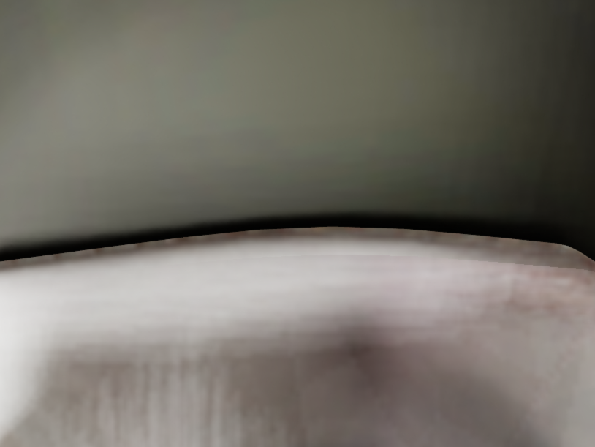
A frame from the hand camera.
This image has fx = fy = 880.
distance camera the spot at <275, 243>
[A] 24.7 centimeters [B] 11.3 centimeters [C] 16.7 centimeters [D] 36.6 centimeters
B
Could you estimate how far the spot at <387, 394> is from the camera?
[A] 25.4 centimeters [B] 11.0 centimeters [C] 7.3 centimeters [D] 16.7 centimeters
B
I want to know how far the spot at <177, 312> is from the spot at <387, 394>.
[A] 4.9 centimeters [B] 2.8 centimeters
B
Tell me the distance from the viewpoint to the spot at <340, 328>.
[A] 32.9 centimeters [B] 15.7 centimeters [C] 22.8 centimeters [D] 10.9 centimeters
D
